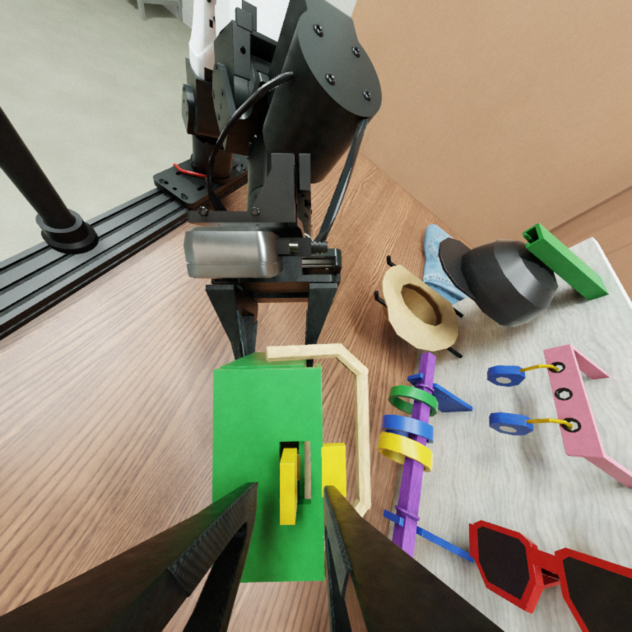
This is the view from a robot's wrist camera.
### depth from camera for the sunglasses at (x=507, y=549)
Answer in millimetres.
165 millimetres

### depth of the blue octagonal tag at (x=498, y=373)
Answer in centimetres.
23.2 centimetres

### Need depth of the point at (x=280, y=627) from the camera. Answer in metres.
0.232 metres

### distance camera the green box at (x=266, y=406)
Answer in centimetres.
11.8 centimetres

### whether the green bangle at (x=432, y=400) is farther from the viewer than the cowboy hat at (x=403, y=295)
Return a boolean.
False

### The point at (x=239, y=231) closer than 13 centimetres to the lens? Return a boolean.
True

